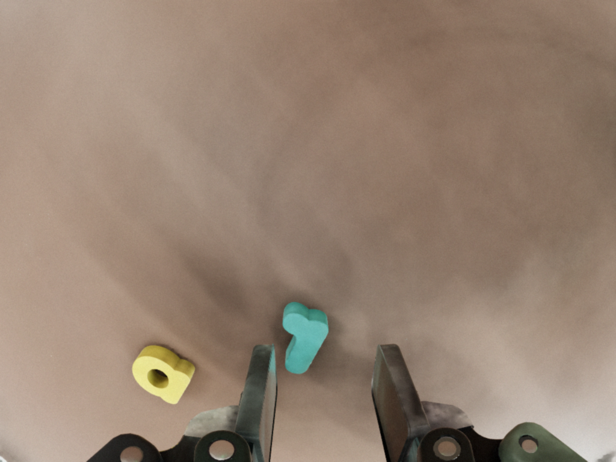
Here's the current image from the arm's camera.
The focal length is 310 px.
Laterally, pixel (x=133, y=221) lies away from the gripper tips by 0.068 metres left.
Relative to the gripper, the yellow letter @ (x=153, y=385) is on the left.
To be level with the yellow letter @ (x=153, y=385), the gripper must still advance 0.009 metres.
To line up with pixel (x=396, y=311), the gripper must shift right.
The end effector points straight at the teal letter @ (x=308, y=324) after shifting 0.005 metres left and 0.010 metres up.
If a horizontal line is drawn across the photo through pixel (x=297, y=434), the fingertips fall above it.
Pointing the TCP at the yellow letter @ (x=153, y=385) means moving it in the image down.
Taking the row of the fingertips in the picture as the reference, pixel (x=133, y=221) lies above it.
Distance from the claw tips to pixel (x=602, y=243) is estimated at 0.149 metres.
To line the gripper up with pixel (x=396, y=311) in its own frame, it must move 0.009 metres up.
